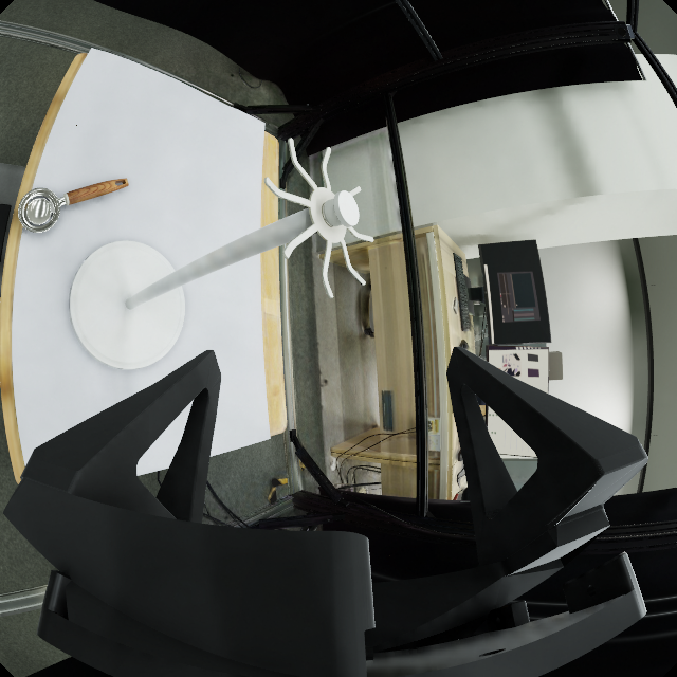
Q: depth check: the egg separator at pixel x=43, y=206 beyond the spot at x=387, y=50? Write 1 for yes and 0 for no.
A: 0
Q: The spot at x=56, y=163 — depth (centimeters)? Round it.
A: 32 centimeters
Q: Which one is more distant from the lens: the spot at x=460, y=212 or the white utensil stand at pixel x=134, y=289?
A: the spot at x=460, y=212
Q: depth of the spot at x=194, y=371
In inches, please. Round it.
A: 4 inches
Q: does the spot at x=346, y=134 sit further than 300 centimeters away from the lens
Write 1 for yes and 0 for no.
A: 0
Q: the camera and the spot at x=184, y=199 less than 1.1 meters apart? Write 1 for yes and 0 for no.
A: 1
